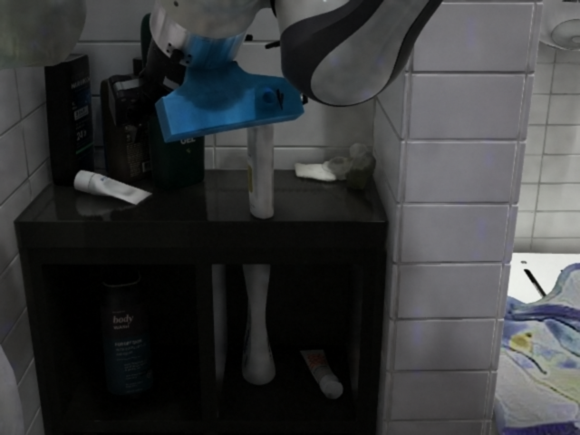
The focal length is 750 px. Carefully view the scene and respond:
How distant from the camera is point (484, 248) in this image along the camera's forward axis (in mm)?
878

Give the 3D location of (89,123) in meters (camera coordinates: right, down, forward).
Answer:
(-0.275, -0.128, 1.026)

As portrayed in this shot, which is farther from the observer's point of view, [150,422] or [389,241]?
[150,422]

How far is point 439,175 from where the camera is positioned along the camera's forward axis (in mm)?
843

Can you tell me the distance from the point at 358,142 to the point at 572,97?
36.56 inches

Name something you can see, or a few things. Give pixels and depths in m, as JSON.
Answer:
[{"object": "white container", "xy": [259, 170], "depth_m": 0.874}, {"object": "small white tube", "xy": [319, 365], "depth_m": 1.083}, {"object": "body wash bottle", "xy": [134, 375], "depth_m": 1.026}, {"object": "white bottle", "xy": [260, 374], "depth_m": 1.060}]

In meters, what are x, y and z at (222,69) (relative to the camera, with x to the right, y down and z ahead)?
(-0.062, -0.135, 0.685)

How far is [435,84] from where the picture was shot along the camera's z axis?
2.640 feet

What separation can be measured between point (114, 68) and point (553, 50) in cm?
112.3

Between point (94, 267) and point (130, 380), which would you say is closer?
point (130, 380)

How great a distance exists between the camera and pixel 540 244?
192.0 centimetres

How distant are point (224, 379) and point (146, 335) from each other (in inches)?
5.65

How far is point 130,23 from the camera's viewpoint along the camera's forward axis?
101.1 centimetres

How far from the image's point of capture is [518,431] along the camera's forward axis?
1.178 m

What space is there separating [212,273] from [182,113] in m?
0.319

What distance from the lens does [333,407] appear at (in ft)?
3.376

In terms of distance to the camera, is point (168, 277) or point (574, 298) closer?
point (168, 277)

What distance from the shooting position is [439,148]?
0.831m
